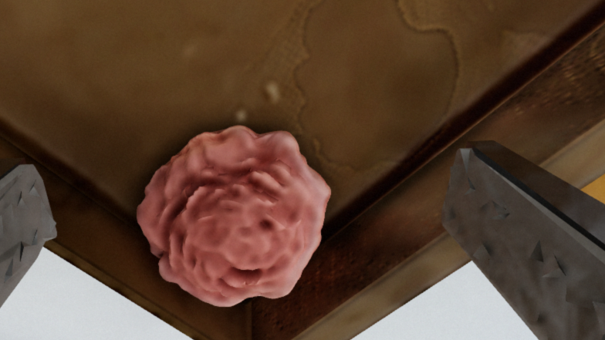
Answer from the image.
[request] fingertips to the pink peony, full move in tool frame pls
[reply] Right 0.5 cm, then down 2.1 cm, then forward 2.6 cm.
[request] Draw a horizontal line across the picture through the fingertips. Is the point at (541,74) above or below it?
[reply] Above.
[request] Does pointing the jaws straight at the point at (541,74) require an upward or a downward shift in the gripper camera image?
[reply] Up.
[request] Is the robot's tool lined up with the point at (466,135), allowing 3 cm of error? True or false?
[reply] False.
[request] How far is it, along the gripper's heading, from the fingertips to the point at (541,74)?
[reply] 5.3 cm.
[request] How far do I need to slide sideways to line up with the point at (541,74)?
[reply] Right 8.2 cm.
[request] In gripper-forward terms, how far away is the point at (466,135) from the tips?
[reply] 5.3 cm.
